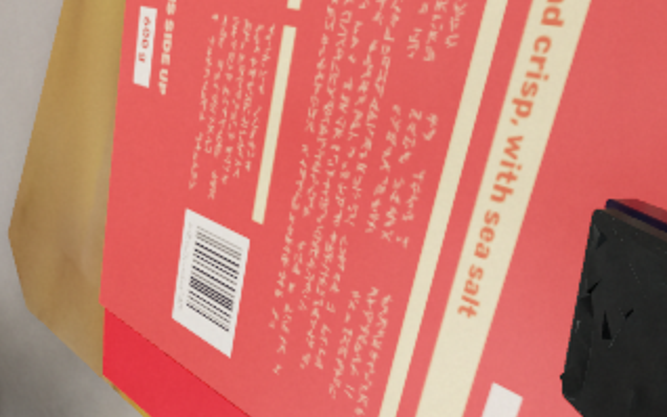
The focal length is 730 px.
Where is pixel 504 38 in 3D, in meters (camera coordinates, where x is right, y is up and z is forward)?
(0.041, 0.041, 0.197)

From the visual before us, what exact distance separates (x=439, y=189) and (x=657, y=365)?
0.13 meters

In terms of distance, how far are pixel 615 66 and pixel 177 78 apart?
0.532 feet

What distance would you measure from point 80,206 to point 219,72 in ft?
0.45

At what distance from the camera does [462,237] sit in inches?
8.14

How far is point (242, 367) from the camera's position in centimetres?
27.0

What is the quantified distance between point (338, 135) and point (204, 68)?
0.07 m

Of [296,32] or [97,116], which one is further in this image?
[97,116]

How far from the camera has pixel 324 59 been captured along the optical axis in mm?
235

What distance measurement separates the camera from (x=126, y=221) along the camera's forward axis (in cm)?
31.6

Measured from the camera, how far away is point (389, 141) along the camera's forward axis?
221 mm

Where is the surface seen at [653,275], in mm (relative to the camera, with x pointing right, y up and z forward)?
(32, -7, 82)

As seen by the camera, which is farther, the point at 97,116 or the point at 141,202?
the point at 97,116

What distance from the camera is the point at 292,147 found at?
0.25m

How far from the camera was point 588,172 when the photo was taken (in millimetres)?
185

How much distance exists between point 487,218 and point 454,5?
0.06 m

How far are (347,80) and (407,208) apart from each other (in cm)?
4.4

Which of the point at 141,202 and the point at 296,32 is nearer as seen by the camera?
the point at 296,32

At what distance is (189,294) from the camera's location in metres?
0.29

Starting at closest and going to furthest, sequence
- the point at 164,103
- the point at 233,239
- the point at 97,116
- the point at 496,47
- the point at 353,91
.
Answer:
the point at 496,47
the point at 353,91
the point at 233,239
the point at 164,103
the point at 97,116

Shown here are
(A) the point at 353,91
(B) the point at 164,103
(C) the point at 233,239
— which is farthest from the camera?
(B) the point at 164,103

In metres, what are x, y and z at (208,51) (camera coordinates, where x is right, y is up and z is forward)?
(-0.047, 0.058, 0.271)

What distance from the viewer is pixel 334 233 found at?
23.6cm
